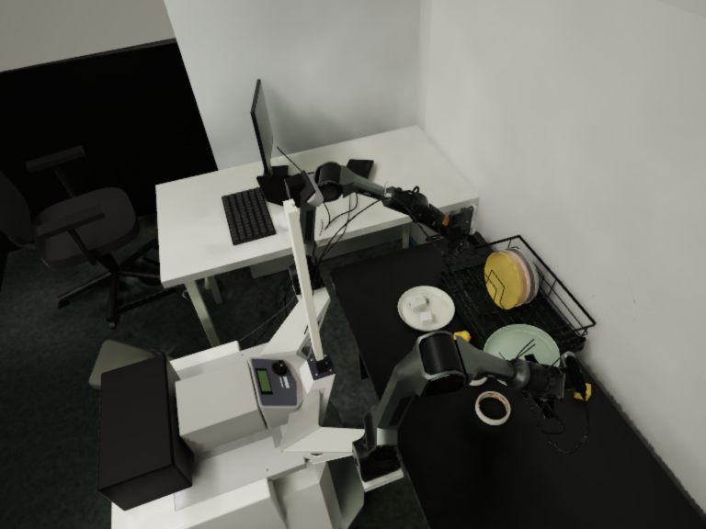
Okay, the white plate seen at 439,301 versus the spot at 302,289: which one's closer to the camera? Answer in a sentence.
Out of the white plate seen at 439,301 and the spot at 302,289, closest to the camera is the spot at 302,289.

Quick one: depth of the spot at 459,127? Answer in a sentence.
From where the picture was taken, the spot at 459,127 is about 1.80 m away.

Who is nearer to the camera, the keyboard seen at 242,210 or the white tape roll seen at 492,422? Answer in a sentence.
Of the keyboard seen at 242,210 and the white tape roll seen at 492,422, the camera is closer to the white tape roll.

I need to know: is the spot at 677,261 over 2 m from the camera? (yes/no)
No

